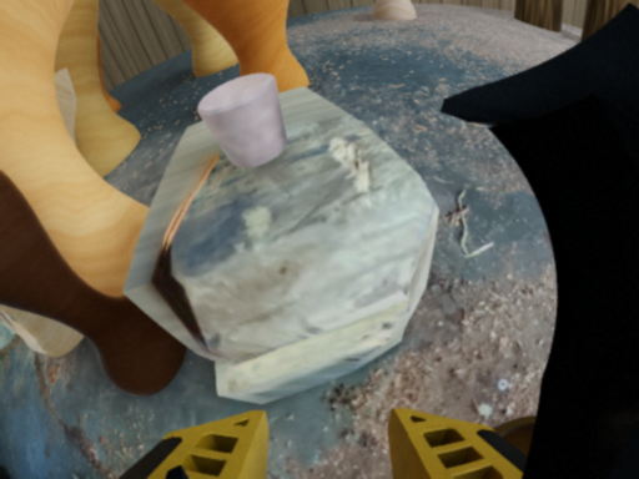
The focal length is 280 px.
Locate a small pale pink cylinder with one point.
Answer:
[260, 134]

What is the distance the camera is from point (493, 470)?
40 mm

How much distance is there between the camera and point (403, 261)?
183 millimetres

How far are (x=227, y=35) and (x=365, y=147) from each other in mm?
634

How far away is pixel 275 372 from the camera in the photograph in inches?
8.06

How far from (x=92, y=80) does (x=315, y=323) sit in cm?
96.6

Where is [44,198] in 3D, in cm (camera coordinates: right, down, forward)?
(-33.8, -5.0, 22.2)

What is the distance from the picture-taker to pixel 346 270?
17.4cm

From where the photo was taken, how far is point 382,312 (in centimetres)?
21.8

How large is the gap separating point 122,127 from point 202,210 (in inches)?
34.42

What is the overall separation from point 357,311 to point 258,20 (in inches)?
26.51

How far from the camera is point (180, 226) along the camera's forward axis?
0.583 ft

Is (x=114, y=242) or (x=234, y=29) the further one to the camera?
(x=234, y=29)

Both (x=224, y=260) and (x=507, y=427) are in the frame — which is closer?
(x=224, y=260)

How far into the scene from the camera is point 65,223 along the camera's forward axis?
0.830 ft

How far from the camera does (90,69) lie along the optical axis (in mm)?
532

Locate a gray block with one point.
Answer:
(275, 247)

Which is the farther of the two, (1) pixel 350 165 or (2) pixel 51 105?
(2) pixel 51 105

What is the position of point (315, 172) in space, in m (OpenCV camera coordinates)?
(-0.003, -0.044, 0.181)
